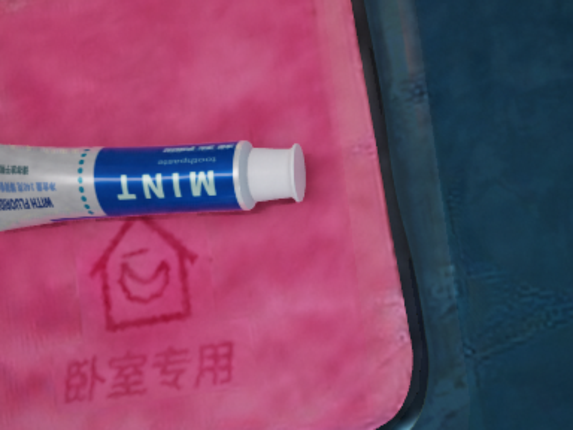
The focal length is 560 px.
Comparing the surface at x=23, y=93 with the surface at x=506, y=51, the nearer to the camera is the surface at x=506, y=51.
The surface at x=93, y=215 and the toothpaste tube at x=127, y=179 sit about 4 cm from each other.
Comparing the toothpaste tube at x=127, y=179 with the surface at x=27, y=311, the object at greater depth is the surface at x=27, y=311.
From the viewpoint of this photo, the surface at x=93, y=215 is 31 cm away.
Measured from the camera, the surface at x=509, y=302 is 29 cm away.
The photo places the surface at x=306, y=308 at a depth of 31 cm.
